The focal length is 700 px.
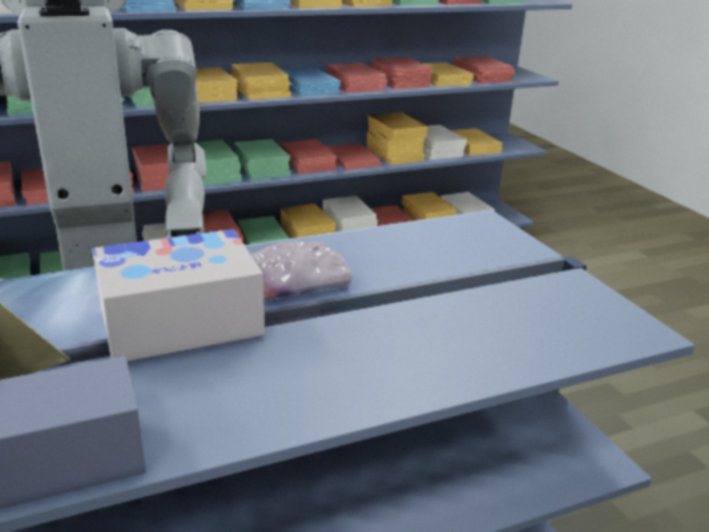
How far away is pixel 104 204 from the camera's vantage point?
5.358ft

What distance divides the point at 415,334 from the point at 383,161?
192.0 cm

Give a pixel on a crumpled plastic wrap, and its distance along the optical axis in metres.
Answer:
(307,258), 1.368 metres

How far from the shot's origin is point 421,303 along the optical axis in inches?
53.75

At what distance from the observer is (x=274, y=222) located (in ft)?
10.322

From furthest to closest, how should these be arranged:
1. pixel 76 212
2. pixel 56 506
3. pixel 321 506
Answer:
pixel 76 212 → pixel 321 506 → pixel 56 506

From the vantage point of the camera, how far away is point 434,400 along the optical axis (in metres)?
1.101

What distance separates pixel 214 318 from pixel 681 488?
5.345ft

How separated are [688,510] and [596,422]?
402 millimetres

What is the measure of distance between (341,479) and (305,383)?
35.7 cm

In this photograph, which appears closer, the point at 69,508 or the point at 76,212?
the point at 69,508

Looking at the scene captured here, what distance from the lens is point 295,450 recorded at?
999mm

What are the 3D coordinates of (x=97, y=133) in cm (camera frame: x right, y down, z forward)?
(-57.8, -29.8, 155.5)

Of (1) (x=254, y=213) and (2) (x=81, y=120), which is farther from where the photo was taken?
(1) (x=254, y=213)

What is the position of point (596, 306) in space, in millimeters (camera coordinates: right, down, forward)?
(479, 80, 1385)

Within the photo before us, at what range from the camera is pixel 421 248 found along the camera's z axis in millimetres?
1583

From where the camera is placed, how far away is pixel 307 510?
131.4 centimetres

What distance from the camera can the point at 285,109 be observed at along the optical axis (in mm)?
3050

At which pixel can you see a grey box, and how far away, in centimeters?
[28,462], 85.5 centimeters
